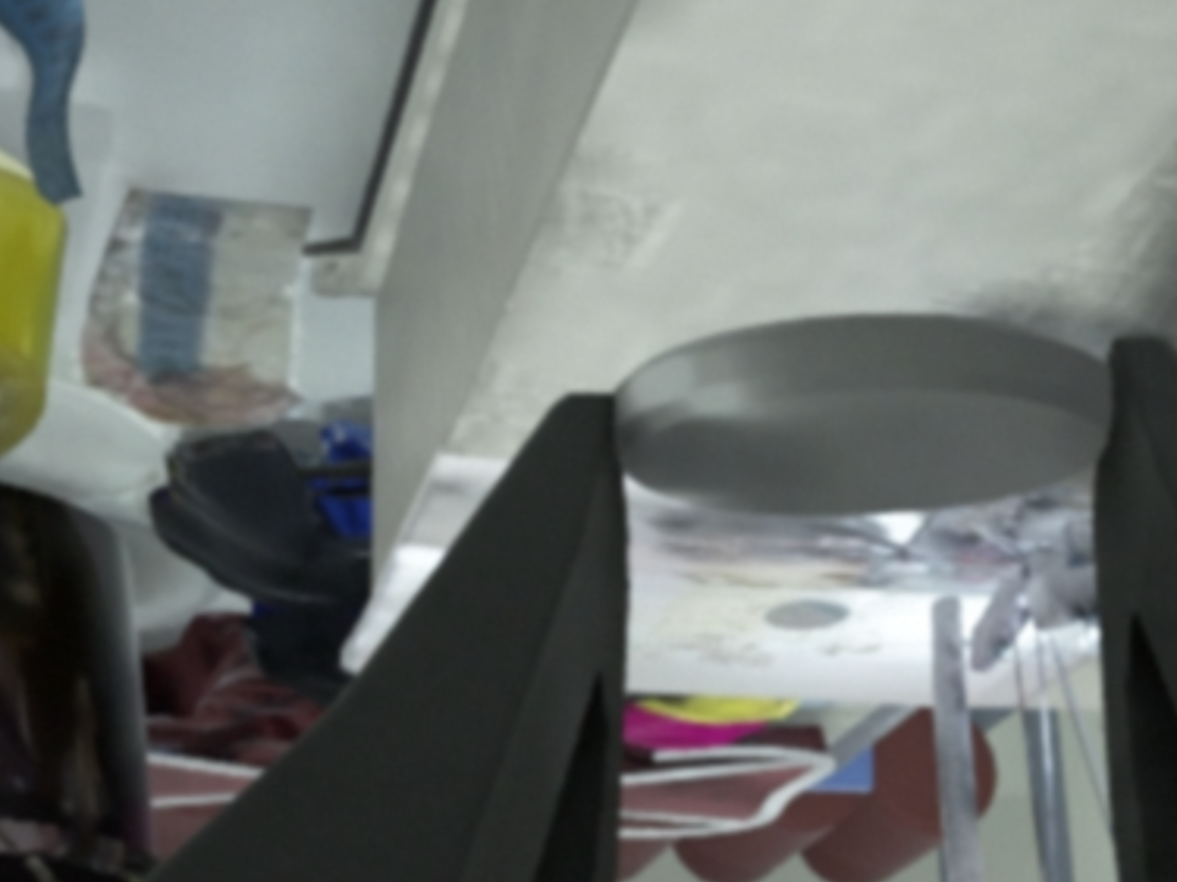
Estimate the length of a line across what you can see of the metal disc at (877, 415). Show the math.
Real size ≈ 2.6 cm
Edge pixels: (615, 415), (1111, 415)
Size in the image = 1111 - 615 = 496 px
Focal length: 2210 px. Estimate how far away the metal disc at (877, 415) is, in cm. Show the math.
Depth = focal length · real size / size in the image = 2210 · 2.6 / 496 = 11.6 cm
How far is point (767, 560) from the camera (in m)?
0.42
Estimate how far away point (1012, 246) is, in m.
0.31
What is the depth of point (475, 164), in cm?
38.6
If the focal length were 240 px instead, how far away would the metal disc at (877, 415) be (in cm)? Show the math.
Depth = focal length · real size / size in the image = 240 · 2.6 / 496 = 1.3 cm
